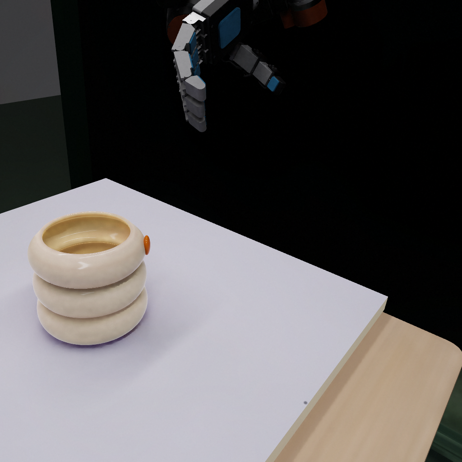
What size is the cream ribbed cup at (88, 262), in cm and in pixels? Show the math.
Real size ~ 13.1 cm
Endpoints: (88, 211), (88, 345)
Size in the image = 345 - 211 = 134 px
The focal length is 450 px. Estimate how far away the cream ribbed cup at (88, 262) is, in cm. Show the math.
Depth = focal length * real size / size in the image = 450 * 13.1 / 134 = 44.0 cm
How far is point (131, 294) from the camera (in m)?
0.42
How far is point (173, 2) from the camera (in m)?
0.91
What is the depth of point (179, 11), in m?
0.91
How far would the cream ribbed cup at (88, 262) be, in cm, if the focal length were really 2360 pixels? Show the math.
Depth = focal length * real size / size in the image = 2360 * 13.1 / 134 = 230.7 cm
